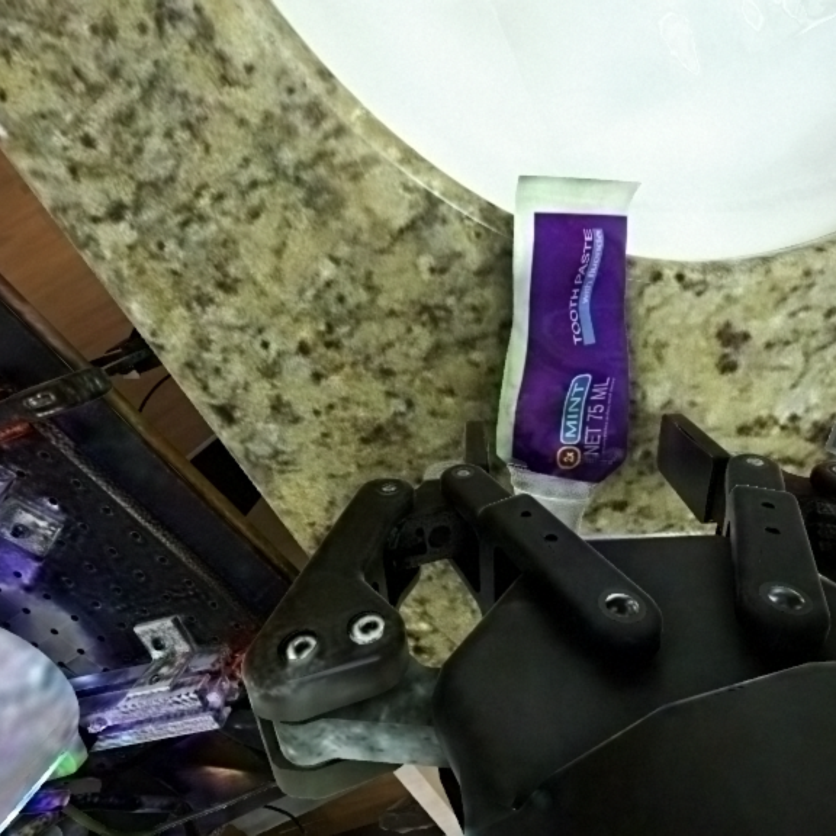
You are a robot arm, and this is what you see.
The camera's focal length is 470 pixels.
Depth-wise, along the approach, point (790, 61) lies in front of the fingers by 0.148 m.
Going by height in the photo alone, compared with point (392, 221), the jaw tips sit lower.
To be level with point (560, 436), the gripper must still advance 0.009 m.
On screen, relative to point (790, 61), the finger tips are lower.
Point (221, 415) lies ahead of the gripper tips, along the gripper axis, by 0.025 m.
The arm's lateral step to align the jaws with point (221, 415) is 0.139 m to the left.
